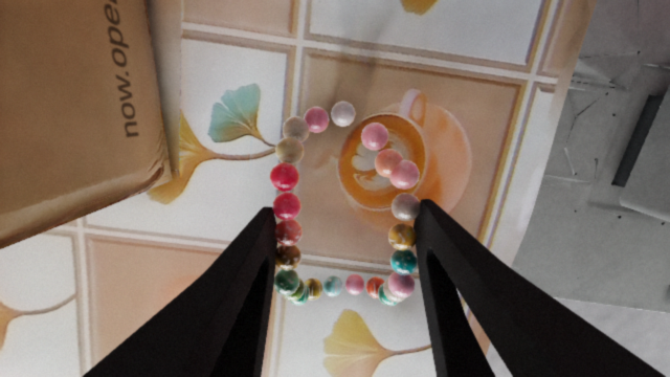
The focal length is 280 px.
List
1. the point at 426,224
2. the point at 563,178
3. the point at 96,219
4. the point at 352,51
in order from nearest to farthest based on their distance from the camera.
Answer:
the point at 426,224 → the point at 352,51 → the point at 96,219 → the point at 563,178

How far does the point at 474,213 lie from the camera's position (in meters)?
0.140

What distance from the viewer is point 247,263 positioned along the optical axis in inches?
2.62

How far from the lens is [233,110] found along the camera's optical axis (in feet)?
0.426

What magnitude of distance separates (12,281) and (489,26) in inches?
10.50

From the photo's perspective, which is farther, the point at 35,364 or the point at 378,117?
the point at 35,364

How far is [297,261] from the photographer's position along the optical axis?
9.5 cm

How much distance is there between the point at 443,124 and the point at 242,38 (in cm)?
9.7

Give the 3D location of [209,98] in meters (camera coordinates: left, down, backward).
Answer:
(0.057, -0.041, -0.129)

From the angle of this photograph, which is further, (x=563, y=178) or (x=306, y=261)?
(x=563, y=178)

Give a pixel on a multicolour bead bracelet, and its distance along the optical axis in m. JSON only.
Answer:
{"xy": [287, 173], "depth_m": 0.086}

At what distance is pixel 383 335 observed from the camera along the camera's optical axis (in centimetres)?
15.7

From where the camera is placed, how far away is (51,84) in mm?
78

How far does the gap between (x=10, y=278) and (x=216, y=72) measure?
0.156 meters

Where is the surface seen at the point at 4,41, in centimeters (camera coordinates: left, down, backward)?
(7.7, -3.4, -6.6)

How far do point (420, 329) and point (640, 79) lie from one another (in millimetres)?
454

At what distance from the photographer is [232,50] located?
12.3 centimetres

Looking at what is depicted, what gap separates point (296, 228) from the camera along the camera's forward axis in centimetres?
9.2
